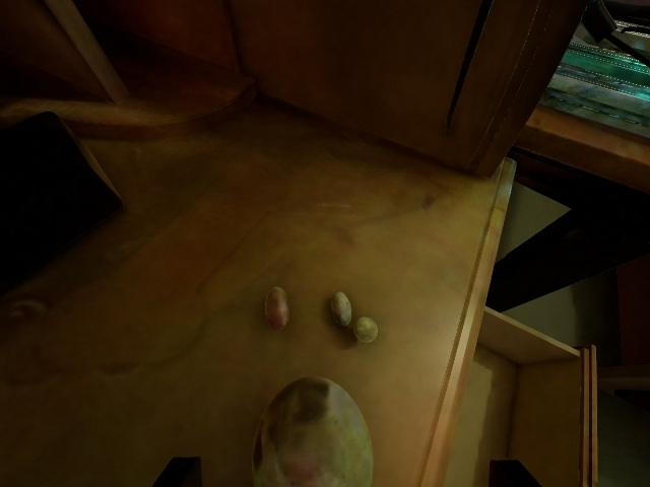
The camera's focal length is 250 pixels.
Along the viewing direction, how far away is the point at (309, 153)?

That's 24 cm.

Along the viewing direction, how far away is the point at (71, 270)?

That's 17 cm.

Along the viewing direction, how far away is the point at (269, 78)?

That's 27 cm.

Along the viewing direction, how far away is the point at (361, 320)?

That's 15 cm.

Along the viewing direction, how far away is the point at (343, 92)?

That's 24 cm.

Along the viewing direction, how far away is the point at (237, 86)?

That's 26 cm.

